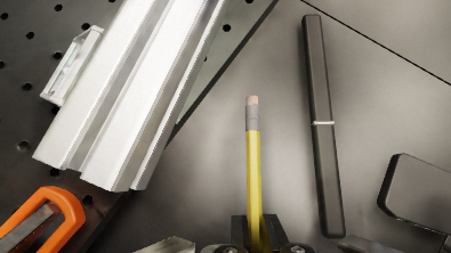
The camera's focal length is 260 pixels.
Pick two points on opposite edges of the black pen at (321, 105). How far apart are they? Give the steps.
Physical size ≈ 13.3 cm
Endpoints: (313, 13), (333, 239)
Size in pixels = √((333 - 313)² + (239 - 13)²) = 227 px
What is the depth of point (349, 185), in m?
0.151
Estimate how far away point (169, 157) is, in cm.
15.8
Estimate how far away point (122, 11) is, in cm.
12.6
